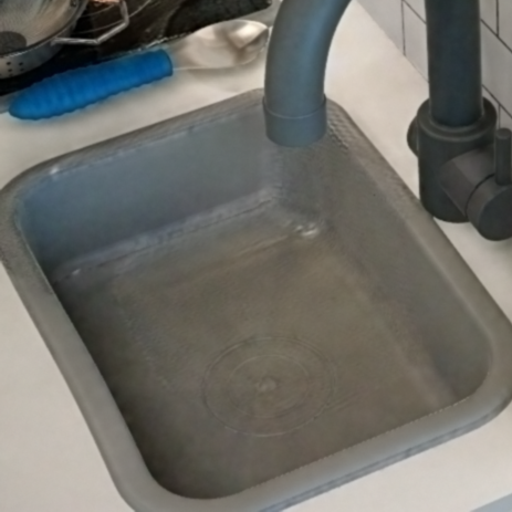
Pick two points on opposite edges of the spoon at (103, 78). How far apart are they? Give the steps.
Physical span ≈ 13.9 cm
Edges: (10, 105), (269, 32)
Span in the image = √((269 - 10)² + (105 - 32)²) = 269 px
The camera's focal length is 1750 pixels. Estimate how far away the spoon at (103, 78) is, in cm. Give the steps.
Distance = focal length · physical span / span in the image = 1750 · 13.9 / 269 = 90.4 cm
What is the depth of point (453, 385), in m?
0.796
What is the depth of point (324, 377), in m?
0.822
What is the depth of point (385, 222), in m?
0.820
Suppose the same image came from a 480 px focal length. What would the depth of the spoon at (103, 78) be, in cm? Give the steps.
Distance = focal length · physical span / span in the image = 480 · 13.9 / 269 = 24.8 cm
